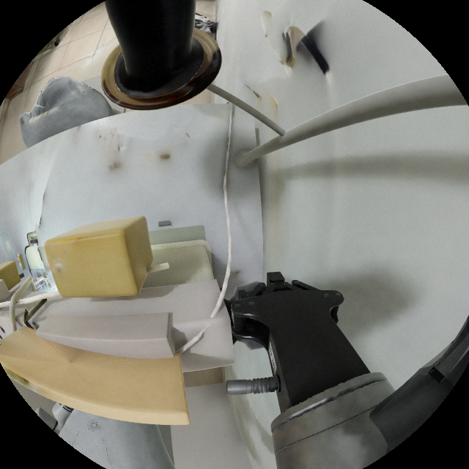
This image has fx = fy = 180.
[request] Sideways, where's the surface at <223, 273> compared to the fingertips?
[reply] 6.2 centimetres to the left
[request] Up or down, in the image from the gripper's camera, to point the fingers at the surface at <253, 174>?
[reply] Up
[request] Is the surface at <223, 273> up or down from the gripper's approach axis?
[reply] Down
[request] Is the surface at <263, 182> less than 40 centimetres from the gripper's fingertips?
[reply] Yes
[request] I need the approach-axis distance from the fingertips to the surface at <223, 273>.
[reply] 16.9 centimetres
